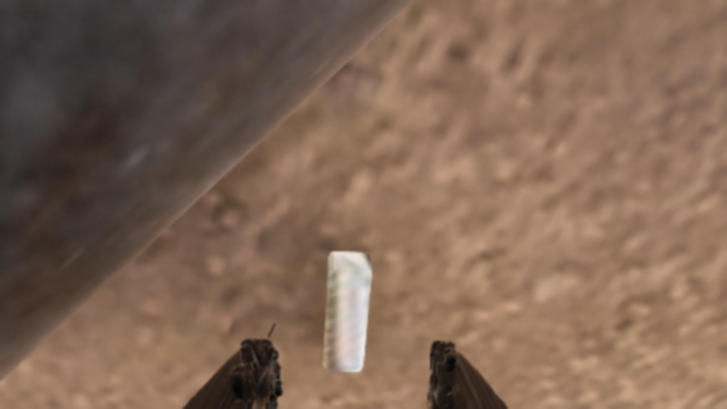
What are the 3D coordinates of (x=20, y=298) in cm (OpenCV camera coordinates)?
(-2.7, 0.8, 5.0)

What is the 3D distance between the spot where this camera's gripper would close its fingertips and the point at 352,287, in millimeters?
14

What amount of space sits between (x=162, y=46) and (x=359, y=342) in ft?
0.261

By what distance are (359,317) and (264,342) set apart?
19 mm

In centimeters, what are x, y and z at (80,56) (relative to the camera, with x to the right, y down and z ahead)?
(-1.6, -0.8, 3.6)

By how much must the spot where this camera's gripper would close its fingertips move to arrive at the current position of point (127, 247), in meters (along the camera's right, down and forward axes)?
(-0.019, -0.023, -0.044)

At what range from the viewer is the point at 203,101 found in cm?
4.3

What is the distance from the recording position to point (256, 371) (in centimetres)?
8.3

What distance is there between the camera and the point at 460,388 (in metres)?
0.081

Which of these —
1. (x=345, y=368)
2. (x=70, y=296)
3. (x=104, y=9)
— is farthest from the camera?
(x=345, y=368)

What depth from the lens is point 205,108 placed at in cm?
4.3

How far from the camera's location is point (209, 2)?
36 millimetres

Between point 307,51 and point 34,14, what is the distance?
0.058 ft

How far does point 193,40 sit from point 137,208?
1.7cm

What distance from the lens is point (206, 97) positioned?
0.139ft

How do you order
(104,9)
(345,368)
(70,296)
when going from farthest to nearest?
(345,368) > (70,296) > (104,9)

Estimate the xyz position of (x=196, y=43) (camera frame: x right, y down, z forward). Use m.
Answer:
(-0.010, -0.010, 0.038)

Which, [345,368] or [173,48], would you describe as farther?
[345,368]

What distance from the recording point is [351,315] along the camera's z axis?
4.16 inches

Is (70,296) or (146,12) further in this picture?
(70,296)

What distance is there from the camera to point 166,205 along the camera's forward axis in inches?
2.06

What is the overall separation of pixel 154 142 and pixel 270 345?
0.179 ft

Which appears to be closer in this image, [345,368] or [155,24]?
[155,24]

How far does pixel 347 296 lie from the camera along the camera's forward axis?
0.103m
